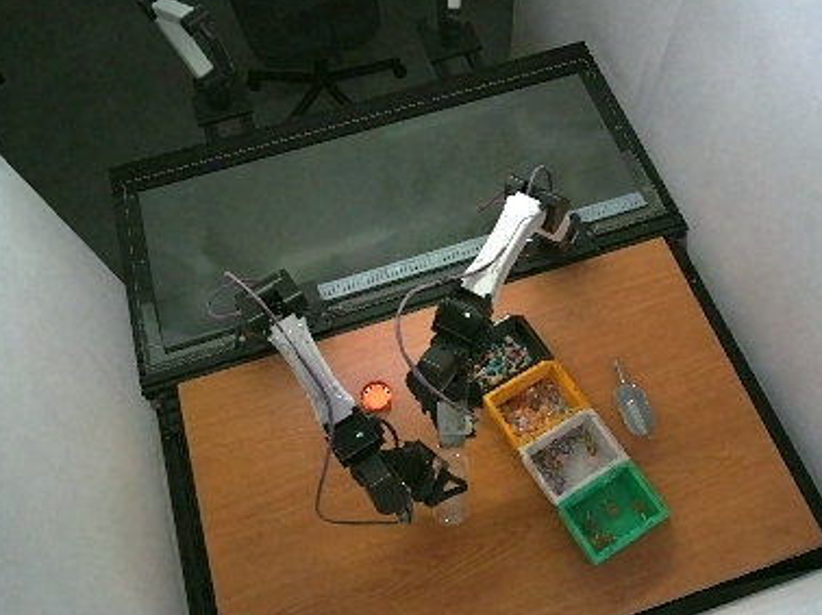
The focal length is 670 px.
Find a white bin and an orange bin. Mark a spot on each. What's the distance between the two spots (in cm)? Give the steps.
White bin: pixel (577, 466), depth ≈ 131.0 cm
Orange bin: pixel (573, 398), depth ≈ 133.0 cm
Gap in the image plane ≈ 13.0 cm
Depth gap = 133.0 − 131.0 = 2.0 cm
Distance = √(gap in the image plane² + depth gap²) = √(13.0² + 2.0²) = 13.2 cm
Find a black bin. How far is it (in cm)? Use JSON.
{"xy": [531, 337], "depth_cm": 137.2}
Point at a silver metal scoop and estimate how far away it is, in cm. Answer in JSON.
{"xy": [631, 405], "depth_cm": 135.5}
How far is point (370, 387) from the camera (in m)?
1.39
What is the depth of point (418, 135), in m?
1.65
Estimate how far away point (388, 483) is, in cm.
101.6
